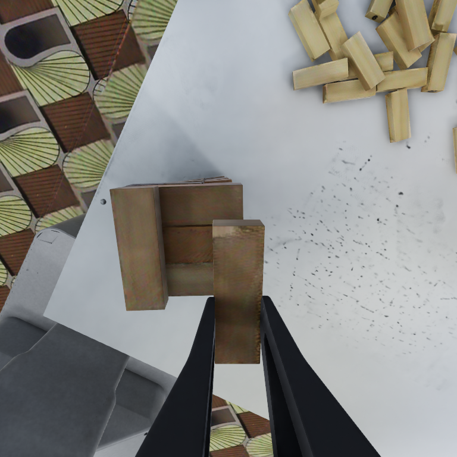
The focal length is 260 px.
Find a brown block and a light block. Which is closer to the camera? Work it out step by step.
Brown block: pixel (238, 269), depth ~ 11.4 cm
Light block: pixel (328, 24), depth ~ 24.6 cm
Depths: 11.4 < 24.6
Closer to the camera: brown block
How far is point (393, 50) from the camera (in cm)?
25.5
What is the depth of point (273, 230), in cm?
30.8
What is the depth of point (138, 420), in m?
0.604
